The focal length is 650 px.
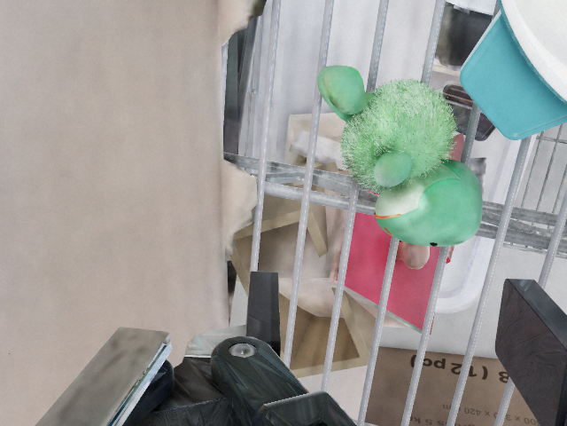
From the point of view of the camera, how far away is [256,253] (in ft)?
0.944

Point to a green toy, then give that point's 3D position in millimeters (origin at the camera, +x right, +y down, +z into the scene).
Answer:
[396,156], at (38, -19, 218)

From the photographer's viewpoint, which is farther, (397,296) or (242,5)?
(397,296)

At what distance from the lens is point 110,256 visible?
0.767 ft

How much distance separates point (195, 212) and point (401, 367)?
88.9 cm

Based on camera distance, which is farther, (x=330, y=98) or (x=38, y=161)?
(x=330, y=98)

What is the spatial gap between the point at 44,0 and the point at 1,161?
49 mm

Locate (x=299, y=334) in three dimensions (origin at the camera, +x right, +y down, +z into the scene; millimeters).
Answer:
(13, 97, 519)

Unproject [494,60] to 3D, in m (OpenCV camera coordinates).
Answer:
(0.059, -0.042, 0.180)

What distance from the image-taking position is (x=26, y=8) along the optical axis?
185 mm

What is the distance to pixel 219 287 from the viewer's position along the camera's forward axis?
290 mm

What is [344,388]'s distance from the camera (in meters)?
1.193

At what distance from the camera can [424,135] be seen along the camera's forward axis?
218mm

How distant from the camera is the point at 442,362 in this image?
1.087 m

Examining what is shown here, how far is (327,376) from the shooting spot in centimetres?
30.4

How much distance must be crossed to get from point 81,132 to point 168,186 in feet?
0.155

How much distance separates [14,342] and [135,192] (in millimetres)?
65

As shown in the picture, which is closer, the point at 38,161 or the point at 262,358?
the point at 262,358
